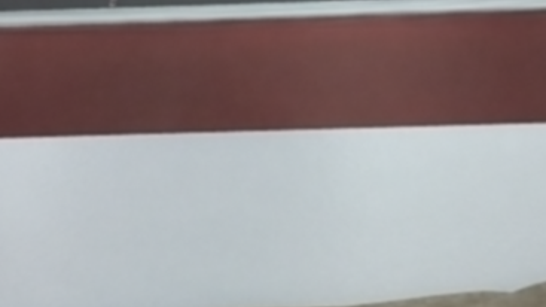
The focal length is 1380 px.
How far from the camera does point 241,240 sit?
54.4 centimetres

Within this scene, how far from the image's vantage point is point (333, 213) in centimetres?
56.0

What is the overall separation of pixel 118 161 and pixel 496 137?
16.9 centimetres

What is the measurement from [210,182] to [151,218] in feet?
0.123

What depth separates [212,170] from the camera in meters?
0.599

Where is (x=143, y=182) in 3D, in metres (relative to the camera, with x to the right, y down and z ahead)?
(-0.055, 0.012, 0.591)

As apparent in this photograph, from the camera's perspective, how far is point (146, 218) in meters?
0.563

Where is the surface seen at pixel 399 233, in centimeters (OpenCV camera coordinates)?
(5.0, 3.2, 54.4)

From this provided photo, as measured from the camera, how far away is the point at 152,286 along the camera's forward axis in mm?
516

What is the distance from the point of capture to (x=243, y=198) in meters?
0.575

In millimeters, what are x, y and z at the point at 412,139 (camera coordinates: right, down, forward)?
(63, -6, 619)

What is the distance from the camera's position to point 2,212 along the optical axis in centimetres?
57.3

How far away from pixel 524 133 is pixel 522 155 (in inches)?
0.88

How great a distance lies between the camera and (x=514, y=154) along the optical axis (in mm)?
602

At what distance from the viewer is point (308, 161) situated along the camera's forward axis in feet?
1.978
